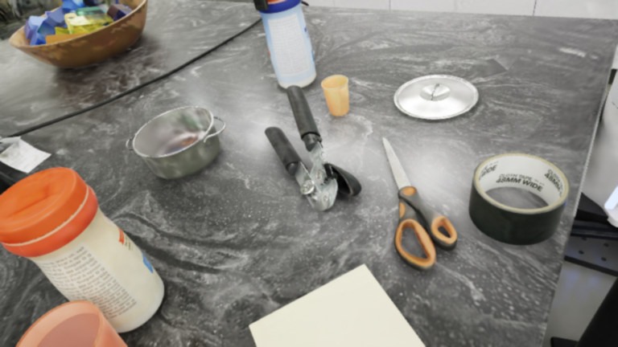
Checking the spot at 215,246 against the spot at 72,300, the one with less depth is the spot at 72,300.
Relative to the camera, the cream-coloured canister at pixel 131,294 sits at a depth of 14.8 inches.
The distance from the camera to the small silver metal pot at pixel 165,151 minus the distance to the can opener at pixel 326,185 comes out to 6.5 inches.
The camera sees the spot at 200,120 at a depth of 24.7 inches.
